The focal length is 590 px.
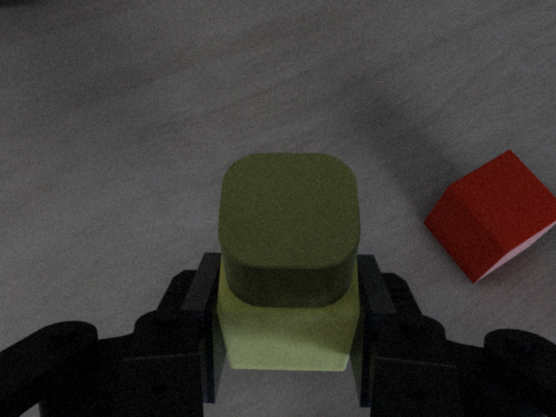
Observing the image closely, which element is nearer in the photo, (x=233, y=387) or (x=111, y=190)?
(x=233, y=387)

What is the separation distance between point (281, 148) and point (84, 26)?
10.9 cm

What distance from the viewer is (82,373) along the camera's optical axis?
0.10m

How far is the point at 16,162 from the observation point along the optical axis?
0.23 m

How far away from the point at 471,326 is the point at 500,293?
19 millimetres

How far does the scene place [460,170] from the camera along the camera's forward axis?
24.7 centimetres

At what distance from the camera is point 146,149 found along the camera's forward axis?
23.9 cm

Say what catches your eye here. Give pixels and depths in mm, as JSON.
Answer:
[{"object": "red cube", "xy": [503, 189], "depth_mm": 208}, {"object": "yellow-green hollow block", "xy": [299, 232], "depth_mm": 115}]

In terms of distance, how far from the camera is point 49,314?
205mm

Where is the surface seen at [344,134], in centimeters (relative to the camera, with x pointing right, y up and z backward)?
(2.8, 3.1, -25.1)

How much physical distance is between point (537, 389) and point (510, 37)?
230 mm

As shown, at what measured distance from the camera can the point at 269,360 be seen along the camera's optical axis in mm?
149

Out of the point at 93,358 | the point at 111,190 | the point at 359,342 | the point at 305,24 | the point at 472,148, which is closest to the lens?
the point at 93,358

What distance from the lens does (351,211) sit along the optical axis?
118 millimetres

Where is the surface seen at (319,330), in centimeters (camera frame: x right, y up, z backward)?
(0.9, -2.7, -13.2)

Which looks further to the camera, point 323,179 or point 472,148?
point 472,148

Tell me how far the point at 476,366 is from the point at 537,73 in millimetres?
208

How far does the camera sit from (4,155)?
0.23 m
